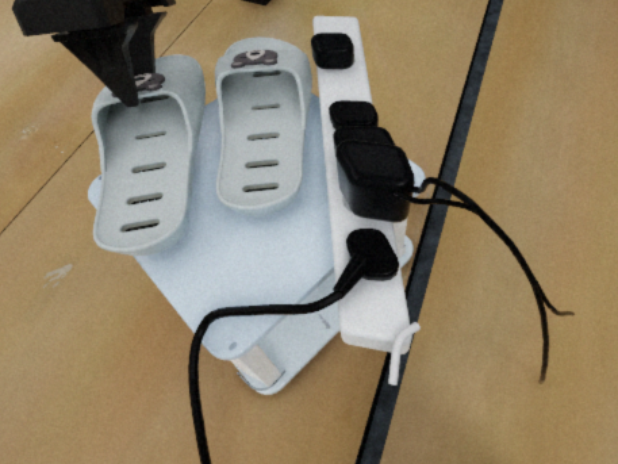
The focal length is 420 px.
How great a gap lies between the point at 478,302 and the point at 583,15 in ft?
1.98

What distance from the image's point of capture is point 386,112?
64.2 cm

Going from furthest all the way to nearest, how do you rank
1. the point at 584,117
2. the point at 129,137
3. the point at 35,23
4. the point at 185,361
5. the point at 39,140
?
1. the point at 39,140
2. the point at 584,117
3. the point at 185,361
4. the point at 129,137
5. the point at 35,23

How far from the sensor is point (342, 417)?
44.4 centimetres

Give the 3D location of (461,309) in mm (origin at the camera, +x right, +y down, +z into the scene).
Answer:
(175, 87, 480)

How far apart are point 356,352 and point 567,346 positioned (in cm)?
22.6

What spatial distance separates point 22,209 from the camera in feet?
2.07

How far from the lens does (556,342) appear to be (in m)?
0.45

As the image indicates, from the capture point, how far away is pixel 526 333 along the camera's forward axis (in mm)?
458

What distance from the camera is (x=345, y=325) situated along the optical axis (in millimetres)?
299

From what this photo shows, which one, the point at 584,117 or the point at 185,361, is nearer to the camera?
the point at 185,361

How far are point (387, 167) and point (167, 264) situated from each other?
20.9 cm

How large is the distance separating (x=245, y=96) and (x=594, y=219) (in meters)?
0.45

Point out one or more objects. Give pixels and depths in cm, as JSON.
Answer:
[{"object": "large black charger", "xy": [369, 191], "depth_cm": 29.9}, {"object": "small black charger", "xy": [338, 45], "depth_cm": 40.9}, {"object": "angled black plug", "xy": [377, 263], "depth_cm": 30.5}]

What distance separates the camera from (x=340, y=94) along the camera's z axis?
41.1cm

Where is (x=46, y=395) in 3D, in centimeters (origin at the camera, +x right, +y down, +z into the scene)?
(-28.0, 17.4, 49.6)

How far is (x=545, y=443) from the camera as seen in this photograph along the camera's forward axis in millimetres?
408

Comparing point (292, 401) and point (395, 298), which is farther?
point (292, 401)
